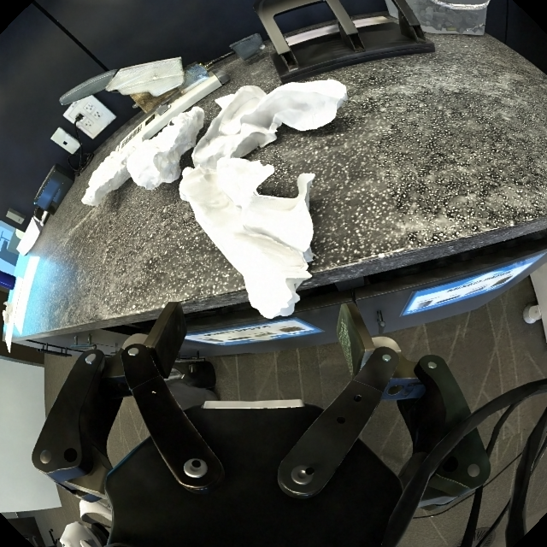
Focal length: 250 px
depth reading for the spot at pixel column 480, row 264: 28.4 cm
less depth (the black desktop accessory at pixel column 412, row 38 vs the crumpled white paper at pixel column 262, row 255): the crumpled white paper
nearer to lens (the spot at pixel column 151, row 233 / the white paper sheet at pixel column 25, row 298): the spot at pixel column 151, row 233
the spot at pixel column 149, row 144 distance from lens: 26.9 cm
